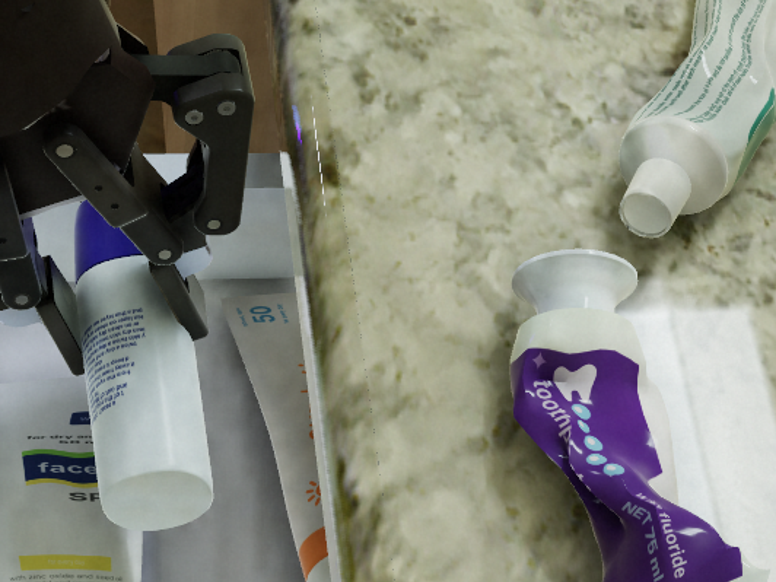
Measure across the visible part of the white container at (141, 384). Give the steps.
Physical size ~ 8.9 cm
Edges: (125, 256), (161, 529)
Size in pixels = sqrt((161 - 125)**2 + (529 - 256)**2) = 275 px
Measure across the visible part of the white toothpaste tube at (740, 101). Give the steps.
Physical size ~ 3.7 cm
Edges: (678, 67), (775, 120)
Size in pixels = sqrt((775 - 678)**2 + (120 - 67)**2) = 111 px
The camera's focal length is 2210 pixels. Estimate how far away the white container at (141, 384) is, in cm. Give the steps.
Distance = focal length * physical size / size in pixels = 2210 * 8.9 / 275 = 71.5 cm
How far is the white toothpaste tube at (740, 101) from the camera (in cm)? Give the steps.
Distance = focal length * physical size / size in pixels = 2210 * 3.7 / 111 = 73.7 cm
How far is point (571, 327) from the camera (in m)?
0.634
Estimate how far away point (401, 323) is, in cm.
66.8
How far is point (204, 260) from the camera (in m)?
0.691
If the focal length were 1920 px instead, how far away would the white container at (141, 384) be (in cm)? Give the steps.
Distance = focal length * physical size / size in pixels = 1920 * 8.9 / 275 = 62.1 cm
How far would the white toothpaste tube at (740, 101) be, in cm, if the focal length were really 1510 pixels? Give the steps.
Distance = focal length * physical size / size in pixels = 1510 * 3.7 / 111 = 50.3 cm
